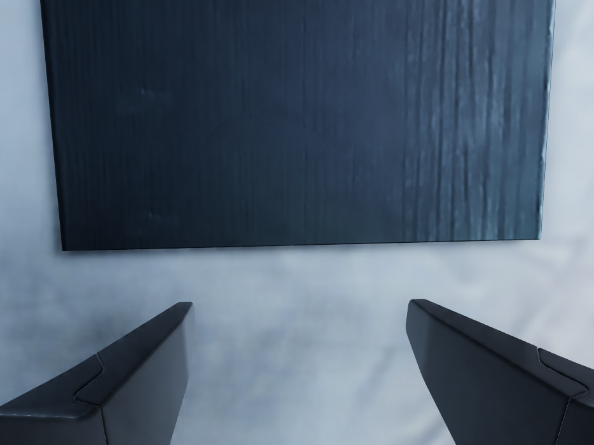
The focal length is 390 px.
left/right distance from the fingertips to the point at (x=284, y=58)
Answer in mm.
Looks like 4 millimeters to the left.
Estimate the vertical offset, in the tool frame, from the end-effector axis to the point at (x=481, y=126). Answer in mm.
51 millimeters up in the tool frame.
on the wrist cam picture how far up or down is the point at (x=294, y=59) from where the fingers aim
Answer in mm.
Should be 70 millimeters up.
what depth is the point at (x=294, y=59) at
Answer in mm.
About 119 millimeters from the camera.
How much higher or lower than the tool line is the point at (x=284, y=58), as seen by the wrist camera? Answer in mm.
Jog 70 millimeters up.
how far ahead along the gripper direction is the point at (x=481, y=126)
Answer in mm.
The point at (x=481, y=126) is 30 millimeters ahead.
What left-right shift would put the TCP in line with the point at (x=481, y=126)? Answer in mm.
58 millimeters to the right or so.
